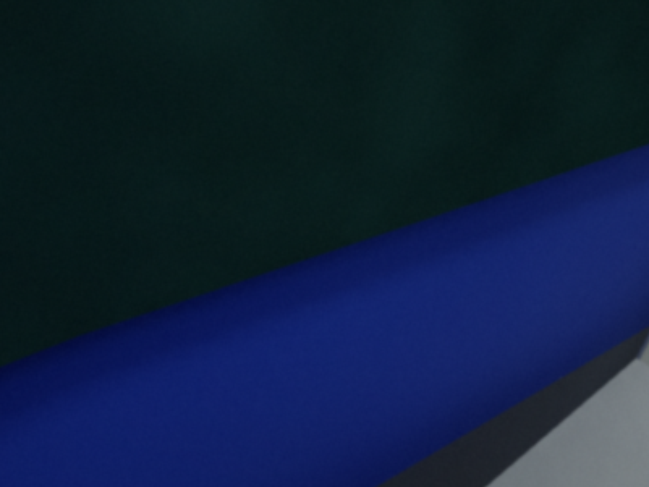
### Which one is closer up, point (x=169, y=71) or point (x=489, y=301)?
Point (x=169, y=71)

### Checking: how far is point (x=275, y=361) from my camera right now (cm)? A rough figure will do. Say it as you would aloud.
Thirty-five centimetres

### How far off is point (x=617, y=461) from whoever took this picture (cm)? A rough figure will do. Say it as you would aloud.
Fifty-three centimetres

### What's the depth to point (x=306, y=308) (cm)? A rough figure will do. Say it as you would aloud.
Thirty-four centimetres

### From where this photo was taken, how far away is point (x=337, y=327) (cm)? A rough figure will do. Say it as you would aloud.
Thirty-seven centimetres

